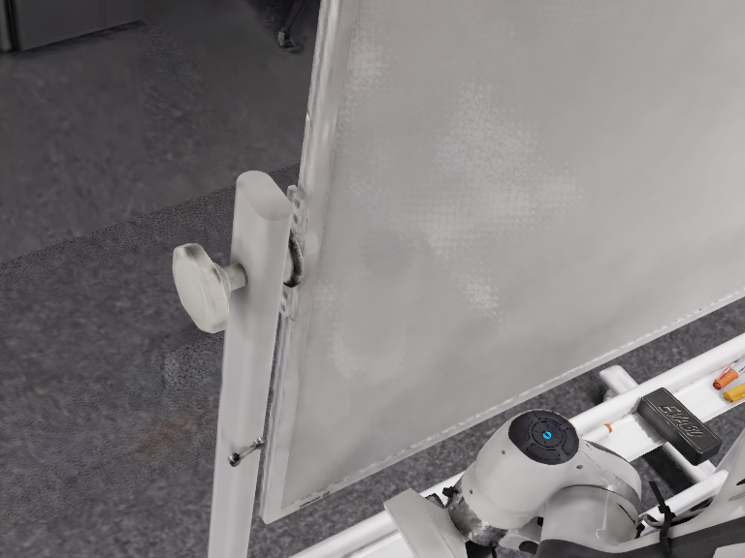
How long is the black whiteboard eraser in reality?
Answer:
13 cm
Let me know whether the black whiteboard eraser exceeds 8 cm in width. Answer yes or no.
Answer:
no
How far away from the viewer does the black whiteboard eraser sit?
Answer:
167 cm
